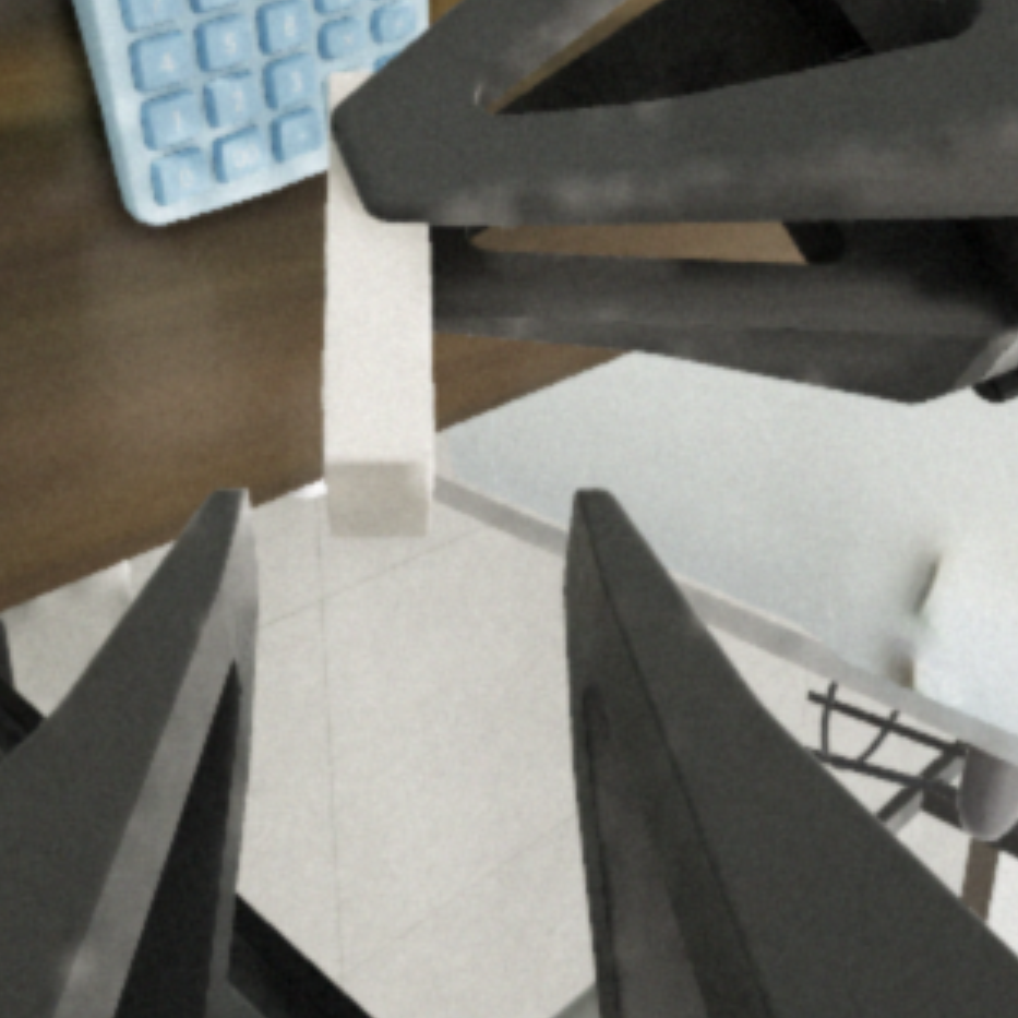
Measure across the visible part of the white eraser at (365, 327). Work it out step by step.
Actual span: about 1.1 cm
Edge pixels: (324, 327), (431, 327)
Span in pixels = 431 - 324 = 107 px
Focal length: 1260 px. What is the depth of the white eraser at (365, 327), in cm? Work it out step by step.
Depth = focal length * actual span / span in pixels = 1260 * 1.1 / 107 = 13.0 cm
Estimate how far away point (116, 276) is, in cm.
38.5
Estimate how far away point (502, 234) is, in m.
0.497
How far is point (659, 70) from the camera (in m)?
0.168
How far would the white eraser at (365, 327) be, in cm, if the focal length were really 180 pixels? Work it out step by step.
Depth = focal length * actual span / span in pixels = 180 * 1.1 / 107 = 1.9 cm
